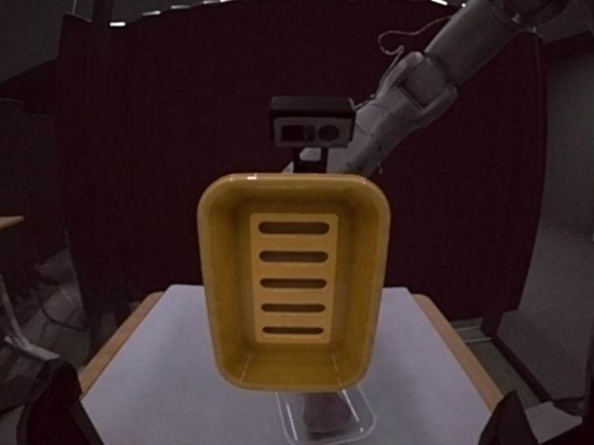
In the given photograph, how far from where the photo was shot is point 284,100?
8.84 inches

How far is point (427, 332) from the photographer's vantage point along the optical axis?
43.6 centimetres

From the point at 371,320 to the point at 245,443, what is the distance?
21.5 cm

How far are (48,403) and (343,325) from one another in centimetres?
16.3

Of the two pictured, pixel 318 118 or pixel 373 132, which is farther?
pixel 373 132

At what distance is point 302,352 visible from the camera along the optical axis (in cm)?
18.5

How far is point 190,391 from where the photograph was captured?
12.31 inches

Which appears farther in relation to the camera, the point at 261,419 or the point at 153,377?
the point at 153,377

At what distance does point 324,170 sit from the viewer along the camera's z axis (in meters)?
0.287

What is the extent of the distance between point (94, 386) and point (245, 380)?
285 mm

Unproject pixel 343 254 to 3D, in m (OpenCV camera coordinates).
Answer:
(0.026, 0.018, 0.168)

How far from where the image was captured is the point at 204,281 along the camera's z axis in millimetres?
146

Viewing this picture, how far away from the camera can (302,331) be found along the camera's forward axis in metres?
0.187

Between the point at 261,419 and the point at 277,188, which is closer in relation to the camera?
the point at 277,188

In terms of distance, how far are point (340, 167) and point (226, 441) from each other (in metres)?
0.343

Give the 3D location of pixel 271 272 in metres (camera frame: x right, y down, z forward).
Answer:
(-0.015, 0.029, 0.170)

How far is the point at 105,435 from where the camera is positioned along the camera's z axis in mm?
221
